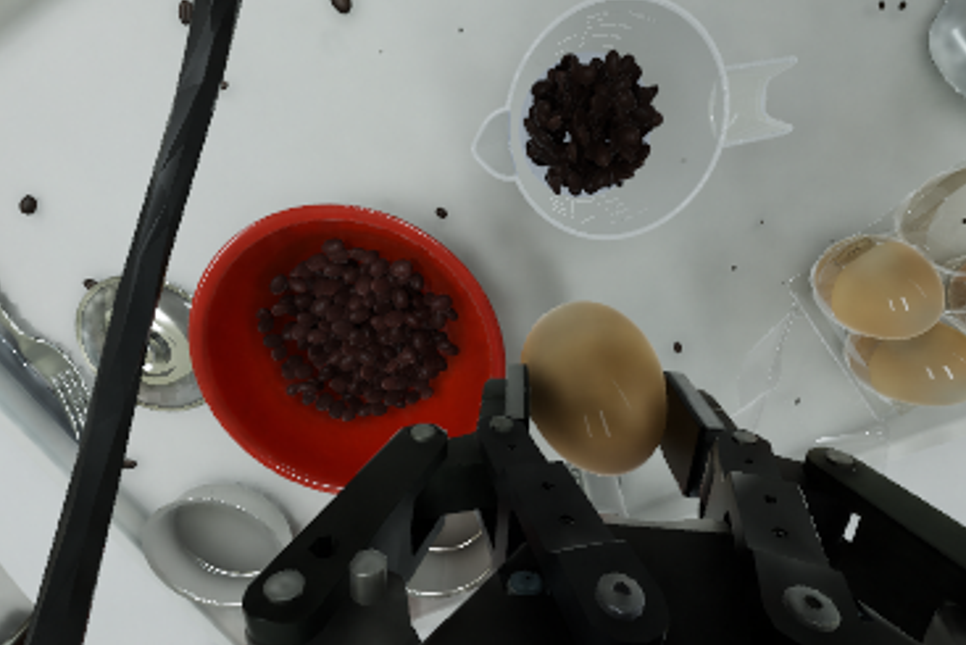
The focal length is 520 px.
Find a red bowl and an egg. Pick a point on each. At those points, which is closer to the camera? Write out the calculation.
Red bowl: at (251, 412), depth ≈ 29.8 cm
Egg: at (593, 343), depth ≈ 15.3 cm
Comparison: 15.3 < 29.8
Closer to the camera: egg
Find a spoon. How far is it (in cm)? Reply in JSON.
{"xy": [964, 35], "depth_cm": 24.7}
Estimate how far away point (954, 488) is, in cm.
35.8
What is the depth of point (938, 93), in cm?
26.0
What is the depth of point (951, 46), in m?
0.247
